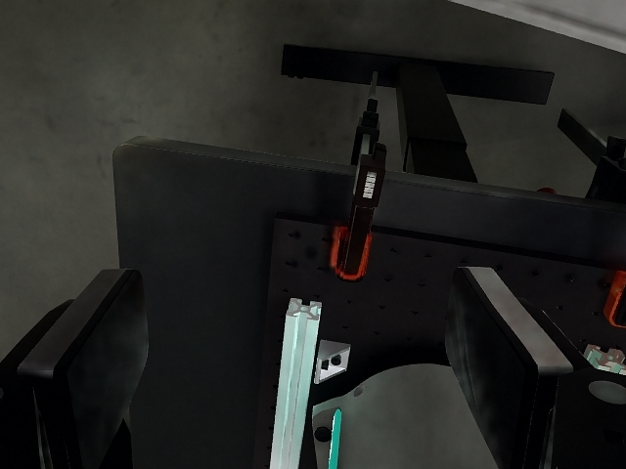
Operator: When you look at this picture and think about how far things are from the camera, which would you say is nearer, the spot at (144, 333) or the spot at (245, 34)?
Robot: The spot at (144, 333)
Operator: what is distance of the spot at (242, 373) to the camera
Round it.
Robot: 0.5 m
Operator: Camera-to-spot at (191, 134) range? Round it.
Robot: 1.4 m
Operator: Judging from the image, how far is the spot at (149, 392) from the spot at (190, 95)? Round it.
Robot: 1.0 m
